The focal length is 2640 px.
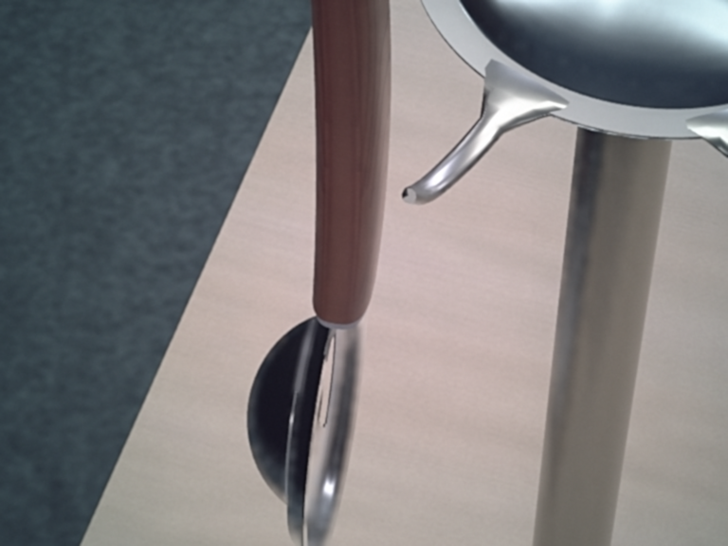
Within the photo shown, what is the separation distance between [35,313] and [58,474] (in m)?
0.12

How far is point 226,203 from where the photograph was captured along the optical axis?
1708 mm

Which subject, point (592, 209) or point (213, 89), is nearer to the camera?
point (592, 209)

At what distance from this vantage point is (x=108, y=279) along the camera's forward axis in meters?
1.67

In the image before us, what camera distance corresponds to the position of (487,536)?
2.723ft

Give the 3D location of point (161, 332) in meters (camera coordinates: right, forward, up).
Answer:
(-0.126, 1.646, -0.037)

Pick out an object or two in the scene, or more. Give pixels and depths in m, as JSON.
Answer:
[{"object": "utensil", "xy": [306, 467], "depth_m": 0.548}]

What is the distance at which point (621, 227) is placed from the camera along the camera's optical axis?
49.5 centimetres

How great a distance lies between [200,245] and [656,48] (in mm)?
1269

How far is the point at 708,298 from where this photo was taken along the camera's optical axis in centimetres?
88.7

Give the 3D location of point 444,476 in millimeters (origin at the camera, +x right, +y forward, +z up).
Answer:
(26, 843, -65)

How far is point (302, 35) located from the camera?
179.6 cm

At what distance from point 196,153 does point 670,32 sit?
131.5 centimetres

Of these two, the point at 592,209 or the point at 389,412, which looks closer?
the point at 592,209

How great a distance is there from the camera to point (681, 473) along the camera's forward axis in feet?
2.77

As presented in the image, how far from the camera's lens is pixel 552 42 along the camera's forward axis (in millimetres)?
430

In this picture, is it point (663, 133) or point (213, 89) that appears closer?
point (663, 133)

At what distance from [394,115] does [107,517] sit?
19.1 centimetres
